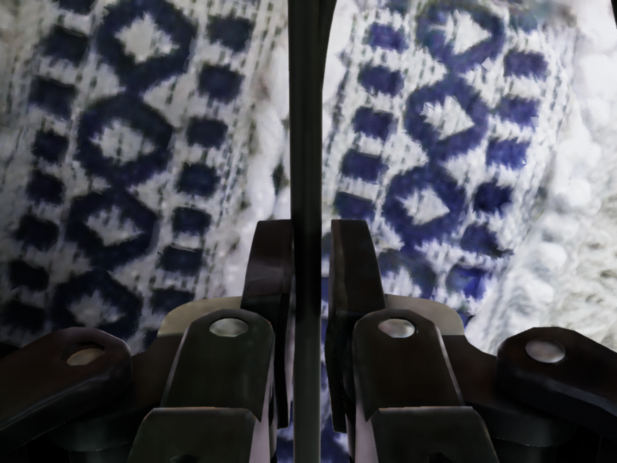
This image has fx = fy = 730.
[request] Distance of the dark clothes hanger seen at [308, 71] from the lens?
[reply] 12.3 cm
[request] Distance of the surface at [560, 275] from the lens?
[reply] 37.6 cm
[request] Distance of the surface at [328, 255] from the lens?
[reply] 35.9 cm
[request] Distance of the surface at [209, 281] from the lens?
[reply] 35.3 cm
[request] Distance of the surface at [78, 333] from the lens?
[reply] 9.7 cm
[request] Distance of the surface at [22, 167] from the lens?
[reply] 32.8 cm
